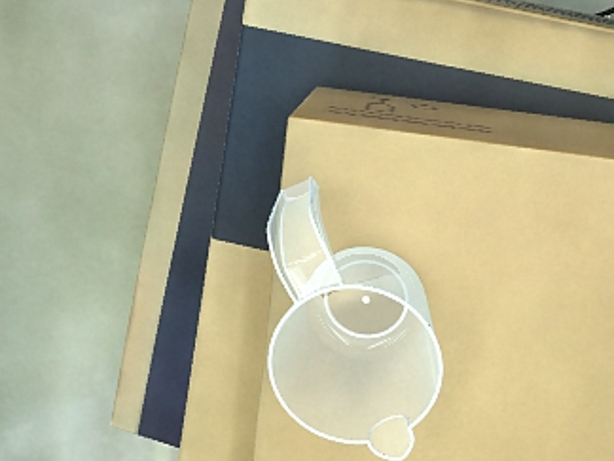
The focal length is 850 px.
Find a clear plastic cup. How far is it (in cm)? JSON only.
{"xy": [343, 387], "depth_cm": 45.5}
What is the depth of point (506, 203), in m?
0.452
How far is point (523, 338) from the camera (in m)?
0.476
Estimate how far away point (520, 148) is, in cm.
44.3
